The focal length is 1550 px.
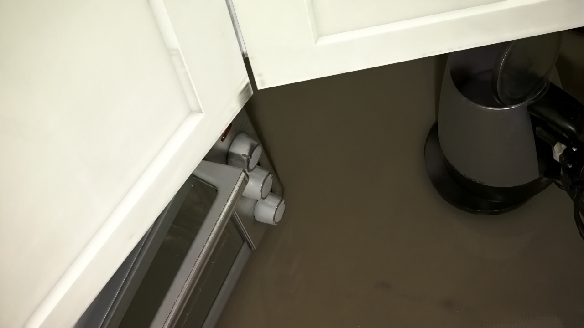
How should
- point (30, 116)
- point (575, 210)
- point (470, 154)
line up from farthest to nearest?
point (470, 154) → point (575, 210) → point (30, 116)

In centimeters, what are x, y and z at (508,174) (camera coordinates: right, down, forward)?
(22.6, 1.1, 161.4)

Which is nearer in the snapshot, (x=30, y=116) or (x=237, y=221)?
(x=30, y=116)

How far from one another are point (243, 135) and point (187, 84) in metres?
0.35

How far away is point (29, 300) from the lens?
1160mm

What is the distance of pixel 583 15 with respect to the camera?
1.27 meters

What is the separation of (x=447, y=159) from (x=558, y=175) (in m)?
0.12

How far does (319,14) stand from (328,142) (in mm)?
558

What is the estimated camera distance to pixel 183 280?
1.41 meters

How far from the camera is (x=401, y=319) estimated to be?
1667 millimetres

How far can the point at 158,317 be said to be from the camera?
1400 mm

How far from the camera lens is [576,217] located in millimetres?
1378

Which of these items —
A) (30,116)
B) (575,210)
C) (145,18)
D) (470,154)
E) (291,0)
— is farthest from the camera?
(470,154)

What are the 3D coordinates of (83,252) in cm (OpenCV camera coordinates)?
(-16.1, 6.8, 119.3)

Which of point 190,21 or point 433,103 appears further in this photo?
point 433,103

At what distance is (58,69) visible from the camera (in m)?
1.02

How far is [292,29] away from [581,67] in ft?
2.10

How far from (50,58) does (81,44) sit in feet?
0.10

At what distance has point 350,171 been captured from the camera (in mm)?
1746

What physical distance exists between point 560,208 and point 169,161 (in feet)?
2.02

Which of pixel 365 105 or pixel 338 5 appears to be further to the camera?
pixel 365 105

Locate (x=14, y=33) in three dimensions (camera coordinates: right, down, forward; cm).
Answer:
(-17.0, -8.0, 94.9)

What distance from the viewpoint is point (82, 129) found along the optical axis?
3.575 ft
